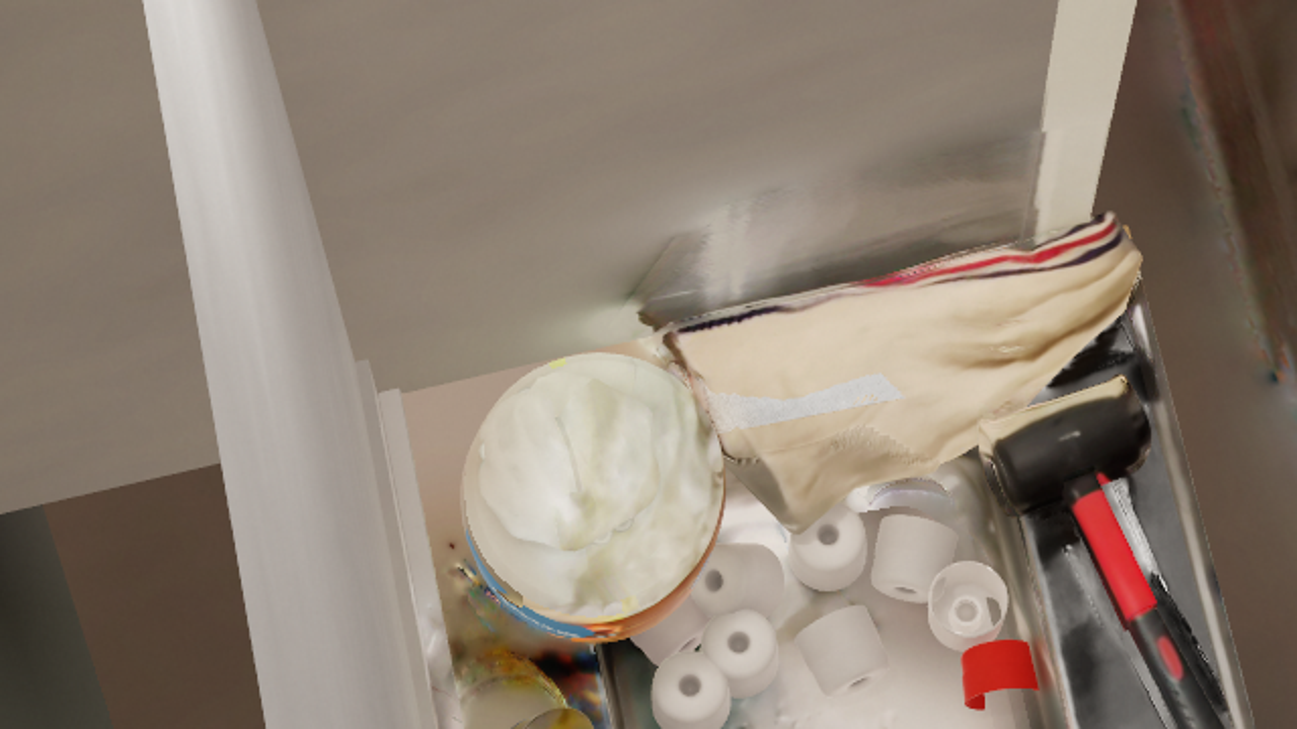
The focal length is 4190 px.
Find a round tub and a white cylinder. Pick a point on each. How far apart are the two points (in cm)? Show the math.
Round tub: at (548, 590), depth ~ 302.4 cm
White cylinder: at (704, 701), depth ~ 318.0 cm
Gap across the image ~ 14.8 cm
Depth gap = 318.0 - 302.4 = 15.6 cm
Total distance = sqrt(gap across the image**2 + depth gap**2) = sqrt(14.8**2 + 15.6**2) = 21.5 cm
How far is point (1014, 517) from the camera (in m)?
3.141
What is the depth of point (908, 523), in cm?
322.1
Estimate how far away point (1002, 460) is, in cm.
311.2
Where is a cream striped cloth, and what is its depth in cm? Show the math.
Position in the image: (975, 312)
Edge pixels: (893, 277), (943, 463)
Size in pixels = sqrt((943 - 893)**2 + (463 - 277)**2) = 193 px
Physical size ~ 14.7 cm
Depth = focal length * physical size / size in pixels = 4190 * 14.7 / 193 = 319.1 cm
